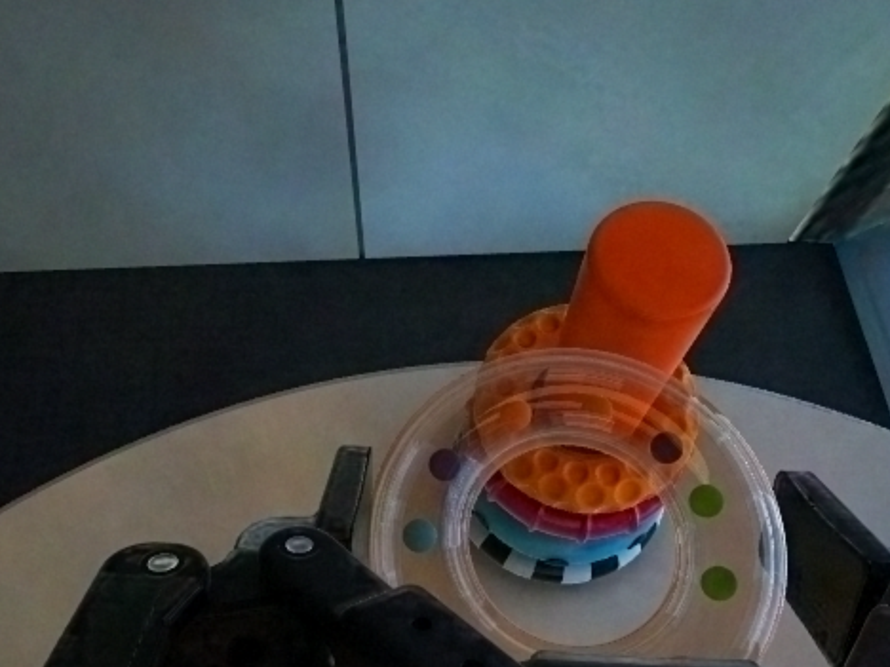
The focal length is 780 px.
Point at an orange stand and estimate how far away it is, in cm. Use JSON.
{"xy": [643, 282], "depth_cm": 21.1}
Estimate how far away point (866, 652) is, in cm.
9.3
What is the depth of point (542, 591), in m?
0.373
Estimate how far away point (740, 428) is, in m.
0.412
